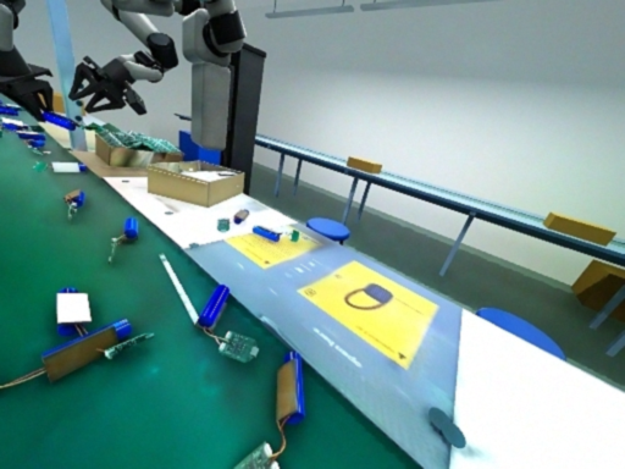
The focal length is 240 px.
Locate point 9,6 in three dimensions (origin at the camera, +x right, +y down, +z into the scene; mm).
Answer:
(-580, -435, 449)

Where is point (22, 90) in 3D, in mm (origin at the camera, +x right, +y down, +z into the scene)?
(-612, -303, 496)

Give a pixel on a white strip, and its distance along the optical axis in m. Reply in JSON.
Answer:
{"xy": [188, 307], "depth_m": 0.333}

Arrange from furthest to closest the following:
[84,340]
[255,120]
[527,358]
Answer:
[255,120], [527,358], [84,340]

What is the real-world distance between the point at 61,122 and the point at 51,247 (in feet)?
1.23

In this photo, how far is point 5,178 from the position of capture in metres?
0.57

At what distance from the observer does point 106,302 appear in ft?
1.03

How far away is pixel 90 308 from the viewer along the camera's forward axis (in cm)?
30.0

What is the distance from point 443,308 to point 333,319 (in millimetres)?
242

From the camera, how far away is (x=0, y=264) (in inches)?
13.07

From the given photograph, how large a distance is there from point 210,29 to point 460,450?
1076mm

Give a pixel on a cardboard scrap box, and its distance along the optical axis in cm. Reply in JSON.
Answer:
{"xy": [200, 194], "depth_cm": 63.2}

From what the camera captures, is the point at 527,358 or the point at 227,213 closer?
the point at 527,358

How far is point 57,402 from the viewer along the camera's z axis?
208 millimetres

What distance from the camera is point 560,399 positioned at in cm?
31.5

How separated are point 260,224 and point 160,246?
23.4cm

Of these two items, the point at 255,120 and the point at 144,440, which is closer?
the point at 144,440

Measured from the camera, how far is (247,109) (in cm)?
94.7

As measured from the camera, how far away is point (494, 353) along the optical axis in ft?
1.21
